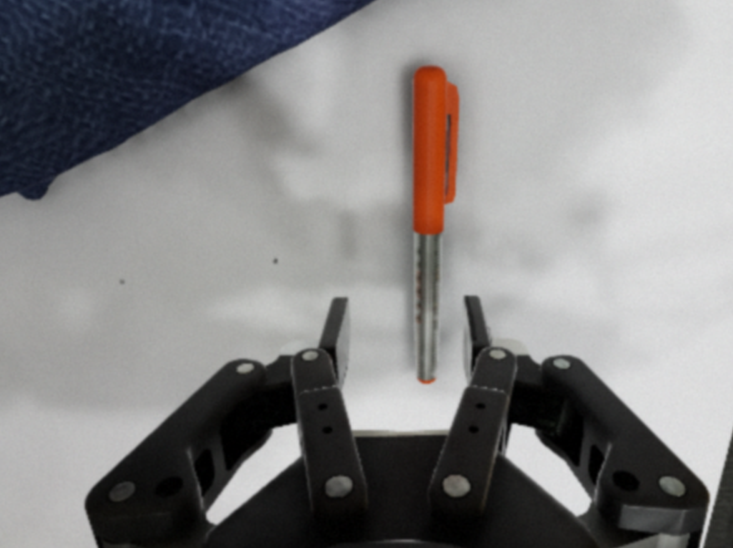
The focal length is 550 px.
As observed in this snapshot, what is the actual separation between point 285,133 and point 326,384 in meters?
0.10

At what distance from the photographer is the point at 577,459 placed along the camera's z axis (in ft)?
0.51

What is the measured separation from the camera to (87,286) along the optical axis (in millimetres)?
256

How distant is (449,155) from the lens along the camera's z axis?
0.21 meters

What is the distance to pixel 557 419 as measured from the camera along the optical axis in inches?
6.35

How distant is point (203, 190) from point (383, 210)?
7.3 cm

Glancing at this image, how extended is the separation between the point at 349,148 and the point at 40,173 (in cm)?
10.8

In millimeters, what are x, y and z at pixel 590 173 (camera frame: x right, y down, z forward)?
(90, -40, 211)

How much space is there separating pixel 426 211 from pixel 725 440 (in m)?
0.20

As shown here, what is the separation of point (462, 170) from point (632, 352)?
120 mm

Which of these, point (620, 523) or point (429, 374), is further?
point (429, 374)

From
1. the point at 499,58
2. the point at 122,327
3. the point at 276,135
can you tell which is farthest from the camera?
the point at 122,327

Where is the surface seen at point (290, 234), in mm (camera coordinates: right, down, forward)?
(-32, -17, 236)

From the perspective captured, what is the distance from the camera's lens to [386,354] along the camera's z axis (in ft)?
0.85

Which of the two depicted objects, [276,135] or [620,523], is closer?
[620,523]

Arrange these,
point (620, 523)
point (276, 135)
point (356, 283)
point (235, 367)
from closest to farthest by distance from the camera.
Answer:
point (620, 523), point (235, 367), point (276, 135), point (356, 283)

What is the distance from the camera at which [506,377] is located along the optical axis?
0.16m

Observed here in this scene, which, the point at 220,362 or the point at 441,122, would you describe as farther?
the point at 220,362

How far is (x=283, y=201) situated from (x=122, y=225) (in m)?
0.07

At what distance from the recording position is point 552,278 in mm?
234

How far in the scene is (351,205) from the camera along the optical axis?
0.744ft

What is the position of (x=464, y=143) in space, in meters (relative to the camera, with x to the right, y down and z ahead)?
(0.039, -0.051, 0.210)

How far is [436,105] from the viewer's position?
19.2cm
